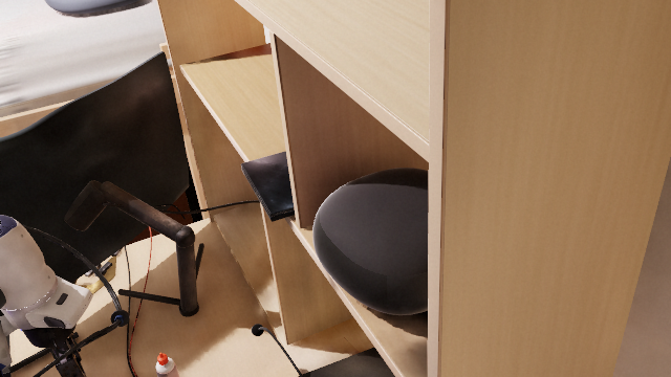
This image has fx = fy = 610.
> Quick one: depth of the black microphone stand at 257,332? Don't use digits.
four feet
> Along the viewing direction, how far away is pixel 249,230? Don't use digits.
six feet
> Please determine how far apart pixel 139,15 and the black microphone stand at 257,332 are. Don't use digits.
five feet
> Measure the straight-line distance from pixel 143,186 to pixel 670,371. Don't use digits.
four feet
